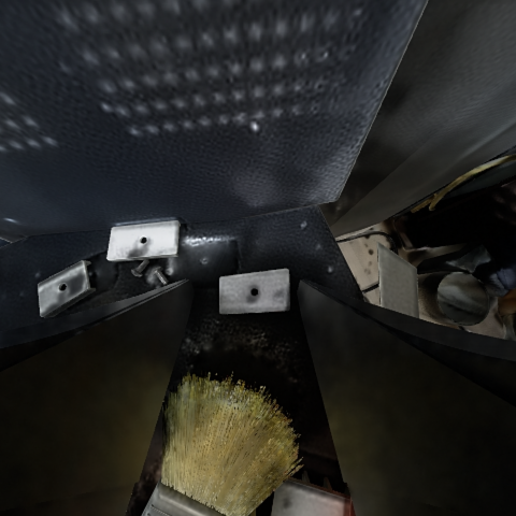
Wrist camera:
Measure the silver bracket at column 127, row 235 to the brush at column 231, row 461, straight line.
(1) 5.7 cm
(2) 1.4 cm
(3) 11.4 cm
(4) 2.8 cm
(3)
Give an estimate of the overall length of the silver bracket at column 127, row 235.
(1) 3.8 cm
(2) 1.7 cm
(1)
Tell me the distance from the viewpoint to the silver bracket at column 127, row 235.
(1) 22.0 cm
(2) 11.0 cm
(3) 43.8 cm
(2)
